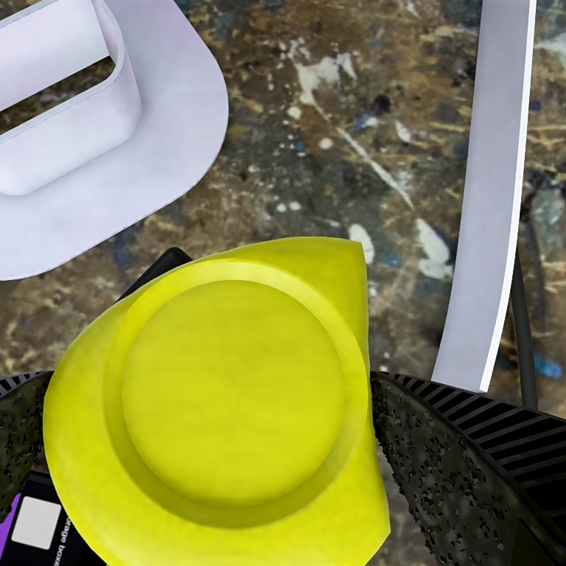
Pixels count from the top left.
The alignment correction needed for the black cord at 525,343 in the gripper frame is 13.5 cm right and 2.5 cm down.
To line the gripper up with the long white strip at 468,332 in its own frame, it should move 10.5 cm right and 1.6 cm down.
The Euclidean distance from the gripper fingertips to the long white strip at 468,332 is 12.9 cm.
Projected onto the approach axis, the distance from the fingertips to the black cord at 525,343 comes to 8.3 cm.
